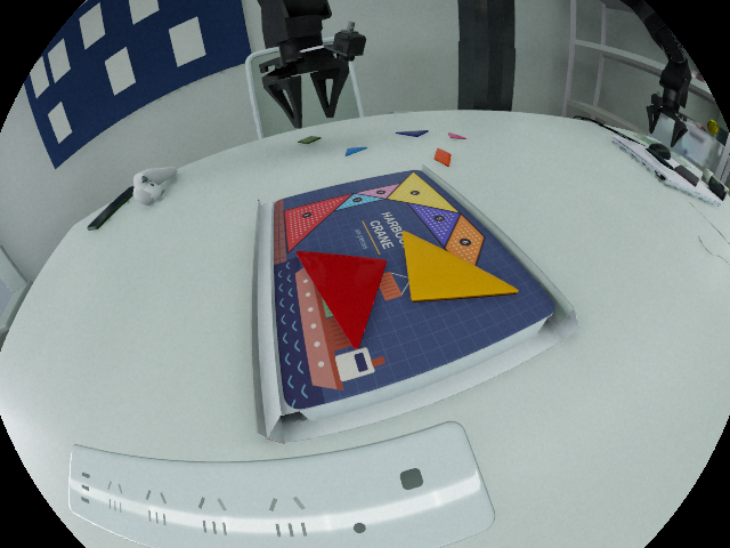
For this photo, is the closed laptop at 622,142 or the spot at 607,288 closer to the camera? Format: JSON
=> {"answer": "spot at 607,288"}
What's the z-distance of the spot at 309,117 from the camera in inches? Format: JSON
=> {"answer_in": 38.9}
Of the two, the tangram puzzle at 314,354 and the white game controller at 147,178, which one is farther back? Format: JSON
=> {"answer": "white game controller"}
